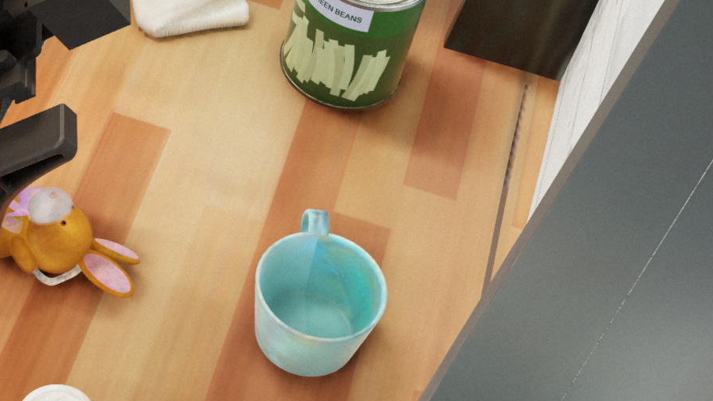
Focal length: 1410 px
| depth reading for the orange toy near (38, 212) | 61.7 centimetres |
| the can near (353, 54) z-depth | 71.0 centimetres |
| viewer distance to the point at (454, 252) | 69.8 centimetres |
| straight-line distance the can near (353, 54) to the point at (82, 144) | 14.1 centimetres |
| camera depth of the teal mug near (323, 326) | 65.0 centimetres |
